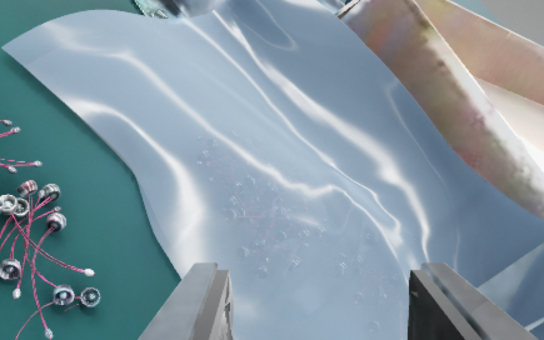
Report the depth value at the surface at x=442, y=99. ~38.5 centimeters
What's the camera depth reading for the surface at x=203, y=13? ~42.1 centimeters
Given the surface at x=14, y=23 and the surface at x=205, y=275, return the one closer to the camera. the surface at x=205, y=275
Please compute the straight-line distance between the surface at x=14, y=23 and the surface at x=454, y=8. ~33.5 centimeters
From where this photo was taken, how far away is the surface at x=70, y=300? ~22.4 centimeters
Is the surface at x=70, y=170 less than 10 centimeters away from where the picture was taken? no
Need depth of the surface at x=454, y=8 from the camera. ~49.8 centimeters
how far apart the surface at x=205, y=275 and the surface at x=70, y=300 ~14.6 centimeters
